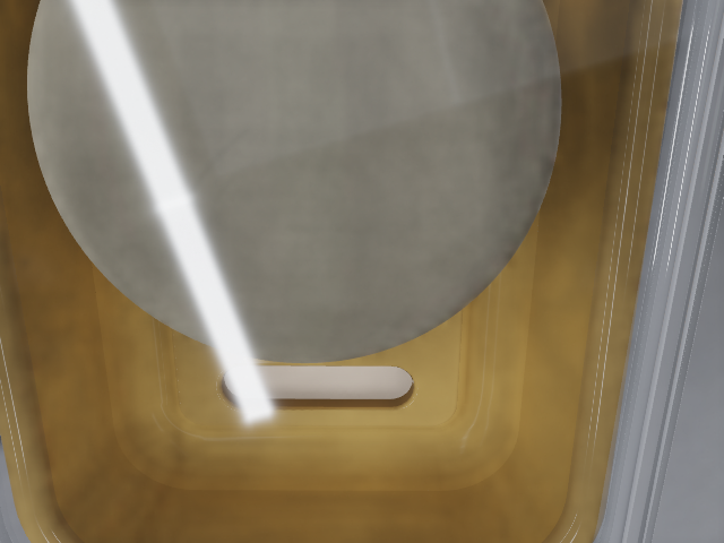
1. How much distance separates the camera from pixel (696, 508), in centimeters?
16.1 centimeters.
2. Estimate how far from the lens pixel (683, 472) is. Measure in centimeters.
15.7 centimeters.
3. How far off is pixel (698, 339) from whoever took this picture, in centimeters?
14.6 centimeters.
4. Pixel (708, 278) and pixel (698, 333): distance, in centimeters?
1.1 centimeters.
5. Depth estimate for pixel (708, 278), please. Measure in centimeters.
14.1 centimeters.
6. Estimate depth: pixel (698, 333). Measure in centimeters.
14.5 centimeters.
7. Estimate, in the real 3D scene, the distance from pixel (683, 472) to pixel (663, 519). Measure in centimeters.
1.2 centimeters.
